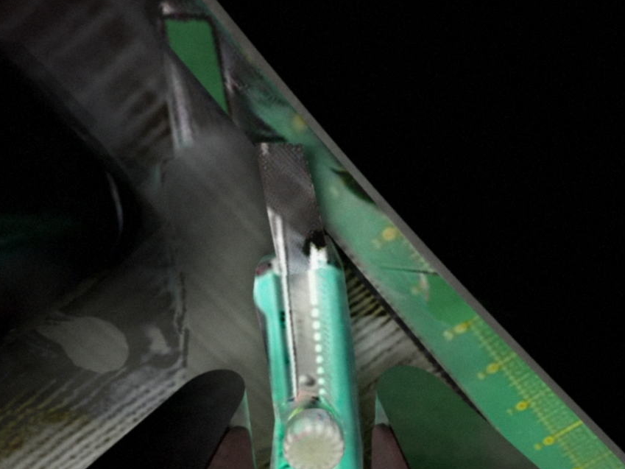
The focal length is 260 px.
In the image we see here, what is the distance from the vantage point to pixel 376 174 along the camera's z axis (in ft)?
0.128

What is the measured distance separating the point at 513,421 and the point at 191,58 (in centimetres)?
19.2

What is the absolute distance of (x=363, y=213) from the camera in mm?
93

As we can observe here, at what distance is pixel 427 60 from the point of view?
2.9cm

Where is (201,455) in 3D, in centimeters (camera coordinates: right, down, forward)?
(-2.5, 5.1, 6.2)

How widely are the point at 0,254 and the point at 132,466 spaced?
0.058 m

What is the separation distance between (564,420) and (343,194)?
143mm

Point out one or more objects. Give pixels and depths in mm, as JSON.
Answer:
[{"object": "teal utility knife", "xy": [309, 439], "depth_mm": 92}]

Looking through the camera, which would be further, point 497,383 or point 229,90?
point 497,383

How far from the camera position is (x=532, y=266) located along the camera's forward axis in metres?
0.042

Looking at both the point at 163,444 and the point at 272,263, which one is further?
the point at 272,263

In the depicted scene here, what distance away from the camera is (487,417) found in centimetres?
11.3

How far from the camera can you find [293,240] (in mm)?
86

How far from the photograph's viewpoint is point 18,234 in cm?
6.4

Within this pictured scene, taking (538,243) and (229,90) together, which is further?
(229,90)

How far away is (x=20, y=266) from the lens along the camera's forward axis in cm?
7.1

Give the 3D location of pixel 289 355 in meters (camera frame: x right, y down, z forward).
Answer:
(-0.008, 0.044, 0.096)

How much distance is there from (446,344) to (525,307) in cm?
7.3
